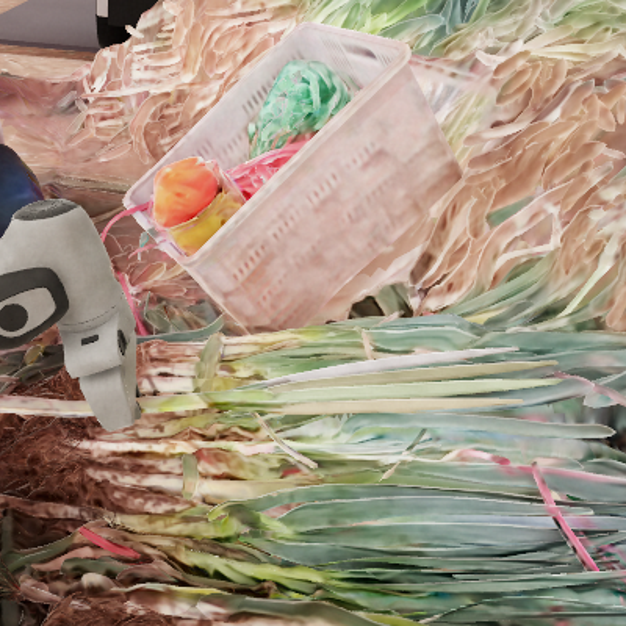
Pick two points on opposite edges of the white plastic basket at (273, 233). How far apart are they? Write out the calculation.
Real size ~ 50.2 cm
Opposite edges: (196, 281), (411, 68)
Size in pixels = sqrt((411 - 196)**2 + (281 - 68)**2) = 303 px
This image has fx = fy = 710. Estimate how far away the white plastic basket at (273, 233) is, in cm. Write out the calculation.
Distance = focal length * real size / size in pixels = 710 * 50.2 / 303 = 117.6 cm
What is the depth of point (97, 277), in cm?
79.0
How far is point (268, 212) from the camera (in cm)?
118.2
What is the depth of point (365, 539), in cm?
86.8
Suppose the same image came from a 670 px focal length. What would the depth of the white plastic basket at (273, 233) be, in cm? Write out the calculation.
Distance = focal length * real size / size in pixels = 670 * 50.2 / 303 = 111.0 cm
